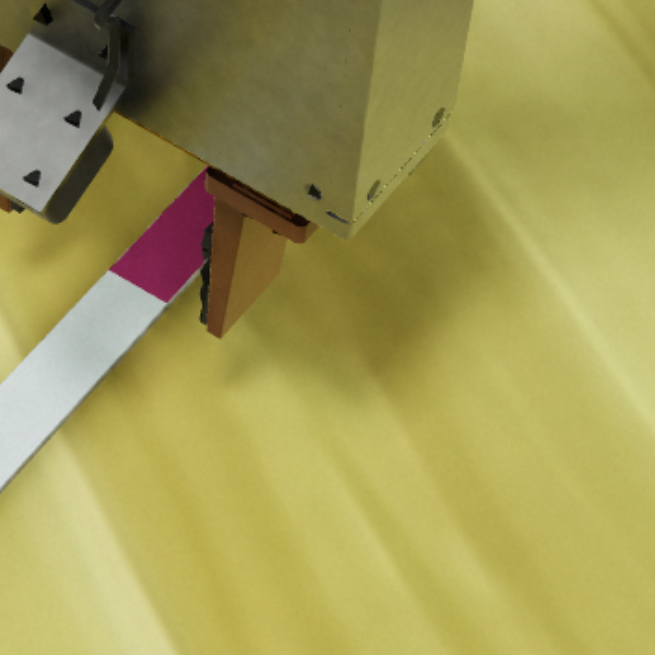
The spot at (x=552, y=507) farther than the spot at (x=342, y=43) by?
About 14.0 cm.

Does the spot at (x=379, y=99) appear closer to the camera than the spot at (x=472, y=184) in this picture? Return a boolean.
True

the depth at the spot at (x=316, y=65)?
About 48.2 cm.

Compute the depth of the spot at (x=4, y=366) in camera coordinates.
About 62.4 cm.

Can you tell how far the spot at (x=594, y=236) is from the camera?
About 66.7 cm.

